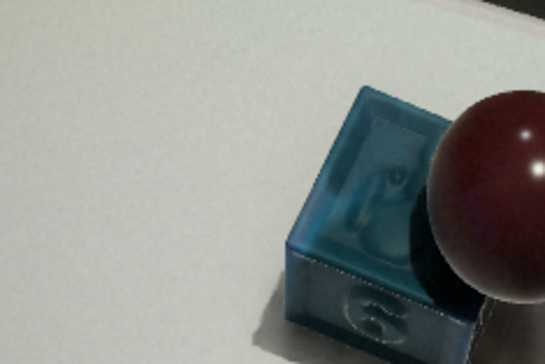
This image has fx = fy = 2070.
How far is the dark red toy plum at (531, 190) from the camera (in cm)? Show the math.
Real span ≈ 5.4 cm
Endpoints: (531, 91), (531, 303)
Apparent span = 303 - 91 = 212 px
Distance from the camera = focal length * real span / apparent span = 2070 * 5.4 / 212 = 52.7 cm
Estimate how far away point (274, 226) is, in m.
0.609
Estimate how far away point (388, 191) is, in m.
0.560
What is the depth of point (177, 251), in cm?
60.2
